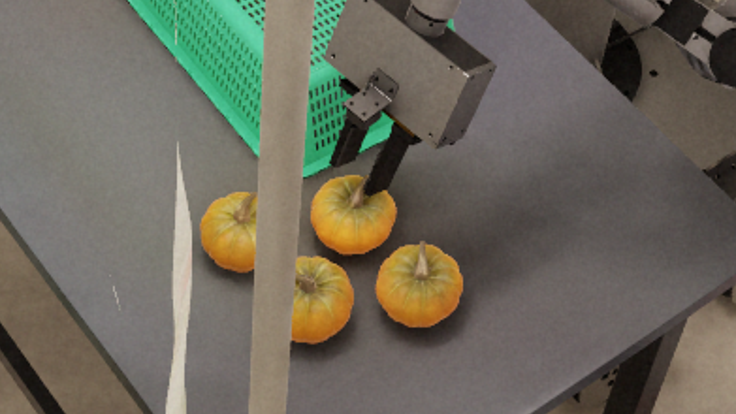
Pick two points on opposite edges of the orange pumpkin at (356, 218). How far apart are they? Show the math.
Real size ~ 7.8 cm
Endpoints: (324, 186), (381, 244)
Size in the image = sqrt((381 - 324)**2 + (244 - 186)**2) = 81 px
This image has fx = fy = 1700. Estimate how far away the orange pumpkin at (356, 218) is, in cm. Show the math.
Depth = focal length * real size / size in the image = 1700 * 7.8 / 81 = 163.7 cm
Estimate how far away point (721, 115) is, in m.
2.40
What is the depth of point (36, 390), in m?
2.11
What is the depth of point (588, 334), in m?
1.60
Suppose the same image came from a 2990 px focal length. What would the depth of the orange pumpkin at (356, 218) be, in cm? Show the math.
Depth = focal length * real size / size in the image = 2990 * 7.8 / 81 = 287.9 cm
